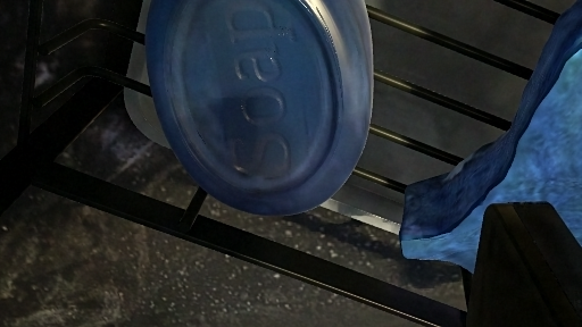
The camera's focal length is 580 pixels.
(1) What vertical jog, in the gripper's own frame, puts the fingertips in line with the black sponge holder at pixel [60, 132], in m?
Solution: down: 0.029
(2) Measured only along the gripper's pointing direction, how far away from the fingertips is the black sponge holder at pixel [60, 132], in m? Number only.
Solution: 0.087
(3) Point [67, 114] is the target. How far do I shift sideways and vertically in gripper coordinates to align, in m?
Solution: left: 0.059, down: 0.028
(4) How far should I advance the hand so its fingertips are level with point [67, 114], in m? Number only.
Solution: 0.097
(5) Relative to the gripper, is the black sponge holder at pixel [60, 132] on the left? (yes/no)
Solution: yes
